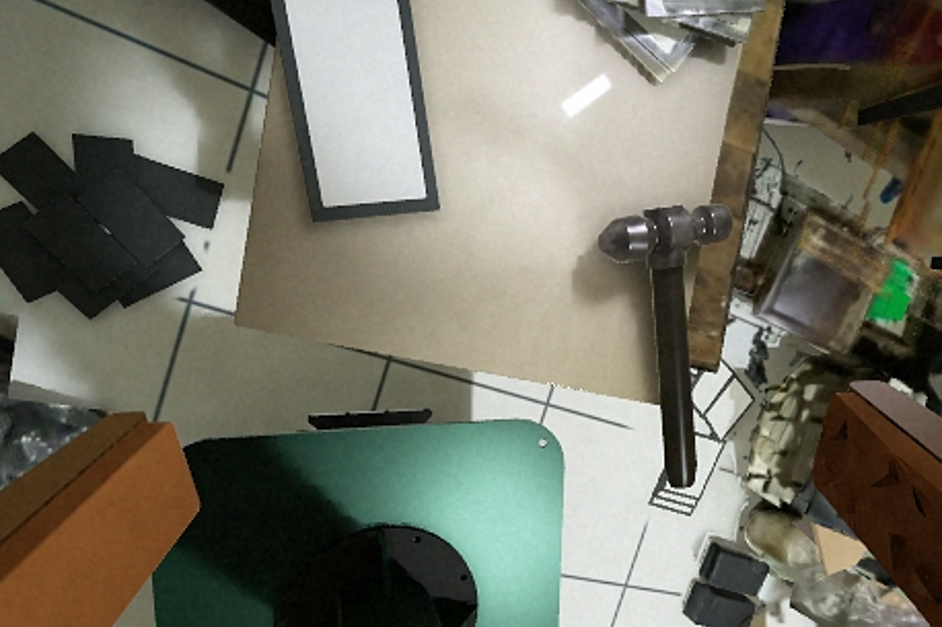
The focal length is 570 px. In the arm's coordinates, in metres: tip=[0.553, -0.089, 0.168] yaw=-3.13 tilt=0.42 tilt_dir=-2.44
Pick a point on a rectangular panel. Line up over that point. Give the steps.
Rectangular panel: at (360, 97)
Spot straight below the gripper: (351, 316)
Error right in the image ≈ 0.014 m
Error up in the image ≈ 0.111 m
Image right, in the arm's axes = (cos(yaw), sin(yaw)) = (cos(-3.13), sin(-3.13)) = (-1.000, -0.012)
Image up, in the arm's axes = (-sin(yaw), cos(yaw)) = (0.012, -1.000)
Move = error right × image right + error up × image up = 0.014 × (-1.000, -0.012) + 0.111 × (0.012, -1.000) = (-0.013, -0.111) m
New position = tip + move = (0.553, -0.089) + (-0.013, -0.111) = (0.540, -0.200) m
Length of the move = √((-0.013)² + (-0.111)²) = 0.112 m
Lined up to begin with (within 0.02 m)? 0.112 ≥ 0.02, so no
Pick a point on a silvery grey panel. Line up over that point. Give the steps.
Silvery grey panel: at (739, 23)
Spot straight below the gripper: (351, 316)
Error right in the image ≈ 0.232 m
Error up in the image ≈ 0.158 m
Image right, in the arm's axes = (cos(yaw), sin(yaw)) = (cos(-3.13), sin(-3.13)) = (-1.000, -0.012)
Image up, in the arm's axes = (-sin(yaw), cos(yaw)) = (0.012, -1.000)
Move = error right × image right + error up × image up = 0.232 × (-1.000, -0.012) + 0.158 × (0.012, -1.000) = (-0.230, -0.161) m
New position = tip + move = (0.553, -0.089) + (-0.230, -0.161) = (0.323, -0.250) m
Length of the move = √((-0.230)² + (-0.161)²) = 0.281 m
Lined up to begin with (within 0.02 m)? 0.281 ≥ 0.02, so no
